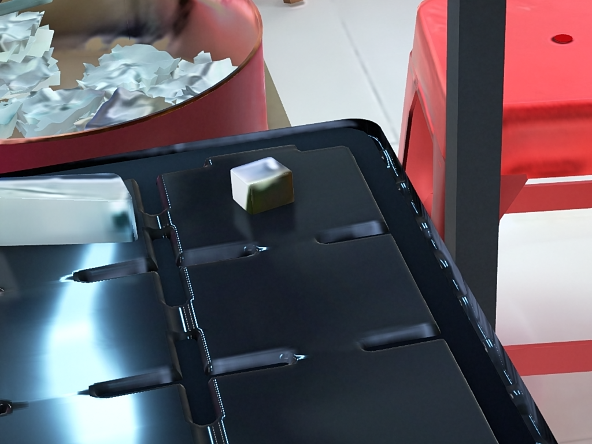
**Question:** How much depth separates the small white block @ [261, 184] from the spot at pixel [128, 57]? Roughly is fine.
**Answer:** 42 centimeters.

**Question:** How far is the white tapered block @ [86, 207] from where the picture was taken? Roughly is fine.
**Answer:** 66 centimeters.

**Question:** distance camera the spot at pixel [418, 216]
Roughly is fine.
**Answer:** 68 centimeters.

